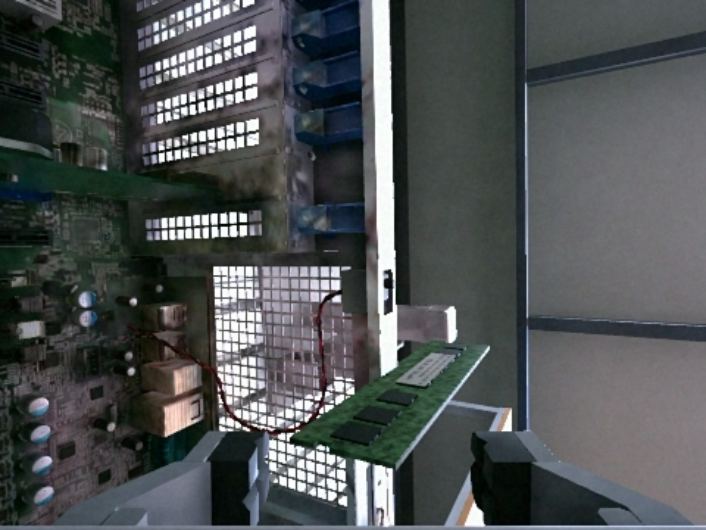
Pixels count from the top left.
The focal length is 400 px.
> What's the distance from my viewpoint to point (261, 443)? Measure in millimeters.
Approximately 97 mm.
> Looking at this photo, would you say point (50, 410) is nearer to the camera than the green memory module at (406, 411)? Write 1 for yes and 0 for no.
0
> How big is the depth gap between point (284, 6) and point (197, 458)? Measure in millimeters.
Approximately 84 mm.
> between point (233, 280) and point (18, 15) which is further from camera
Point (233, 280).
